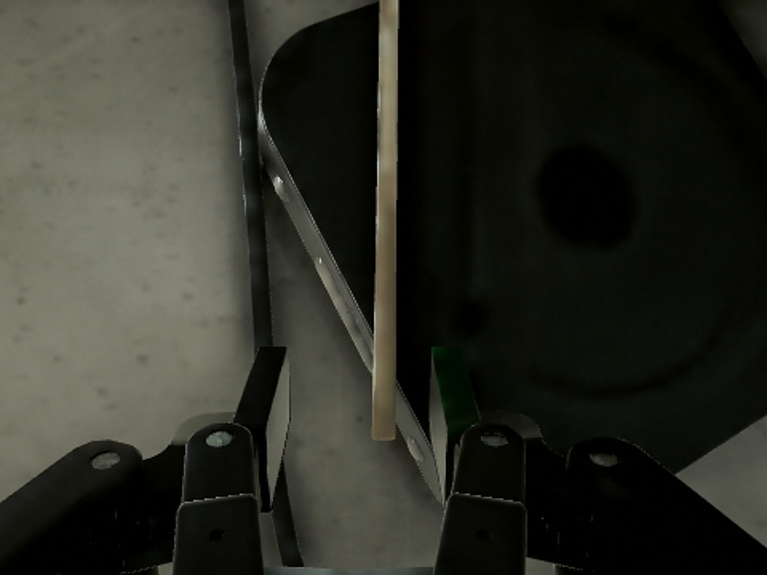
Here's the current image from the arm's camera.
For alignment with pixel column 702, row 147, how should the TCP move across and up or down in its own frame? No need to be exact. right by 11 centimetres and up by 5 centimetres
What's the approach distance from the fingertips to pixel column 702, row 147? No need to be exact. 8 centimetres
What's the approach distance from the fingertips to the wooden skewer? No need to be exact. 1 centimetre
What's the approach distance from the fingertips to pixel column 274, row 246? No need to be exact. 7 centimetres
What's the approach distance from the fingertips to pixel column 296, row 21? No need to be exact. 12 centimetres
